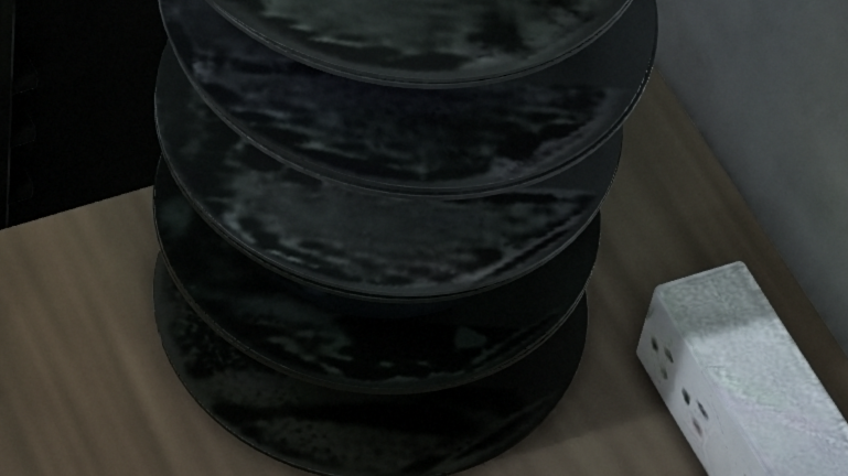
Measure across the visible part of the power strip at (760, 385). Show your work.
Real size ≈ 6.7 cm
Edges: (684, 435), (804, 357)
Size in pixels = √((804 - 684)² + (435 - 357)²) = 143 px
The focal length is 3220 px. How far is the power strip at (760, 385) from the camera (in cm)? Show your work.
Depth = focal length × real size / size in pixels = 3220 × 6.7 / 143 = 150.9 cm
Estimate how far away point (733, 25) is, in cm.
152.0
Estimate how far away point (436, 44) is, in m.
1.229
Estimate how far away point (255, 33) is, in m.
1.228
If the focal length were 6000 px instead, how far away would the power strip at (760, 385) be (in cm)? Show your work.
Depth = focal length × real size / size in pixels = 6000 × 6.7 / 143 = 281.1 cm
